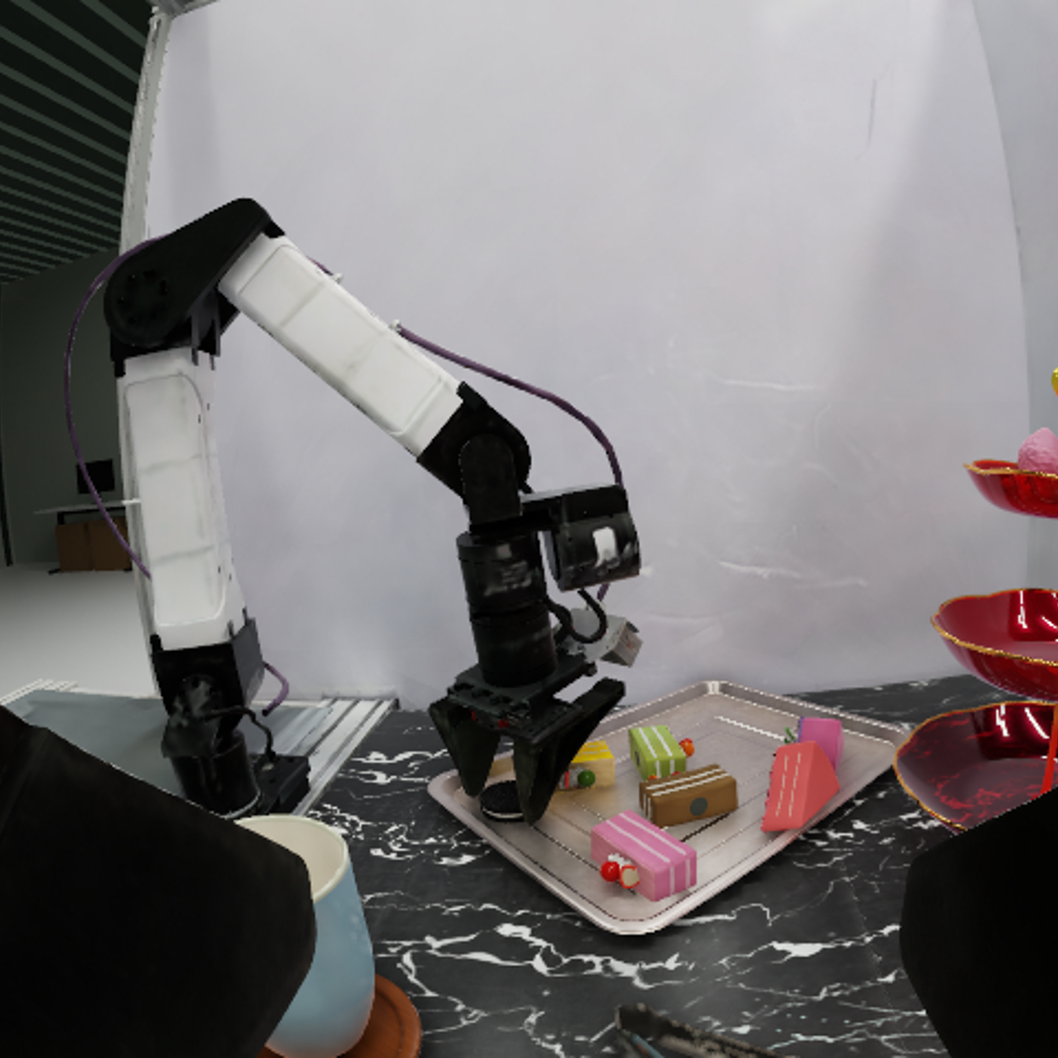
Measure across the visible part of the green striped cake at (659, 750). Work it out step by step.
True size: about 5.2 cm
Edges: (630, 755), (693, 746)
Apparent size = sqrt((693 - 630)^2 + (755 - 746)^2) = 64 px
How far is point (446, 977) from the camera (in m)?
0.312
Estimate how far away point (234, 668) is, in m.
0.403
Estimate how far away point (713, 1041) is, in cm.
25.1
